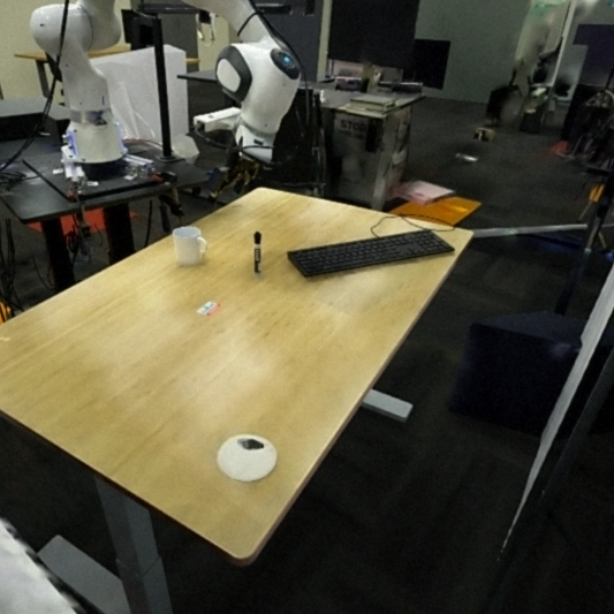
Which one is more in the foreground, the point at (259, 152) or the black keyboard seen at (392, 252)?

point at (259, 152)

The white mug seen at (186, 243): less than 200 cm from camera?

Yep

Which is further into the scene, the point at (213, 194) or the point at (264, 449)?

point at (213, 194)

I'd like the distance from the camera to the point at (281, 69). [centimetres]

93.9

